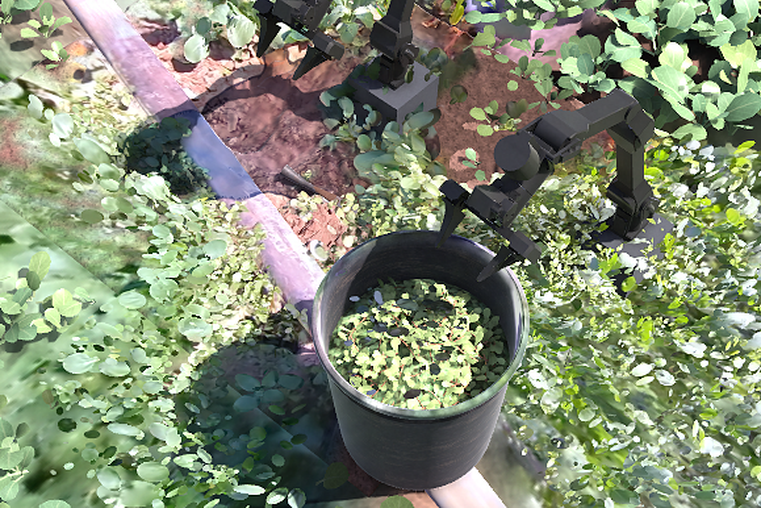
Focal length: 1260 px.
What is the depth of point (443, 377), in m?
2.031
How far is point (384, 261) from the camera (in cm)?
213.5
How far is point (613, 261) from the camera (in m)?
2.422
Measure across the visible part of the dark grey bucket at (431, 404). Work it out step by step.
True size: about 44.7 cm
Edges: (362, 469), (455, 234)
Apparent size = sqrt((455 - 362)^2 + (469 - 234)^2) = 253 px
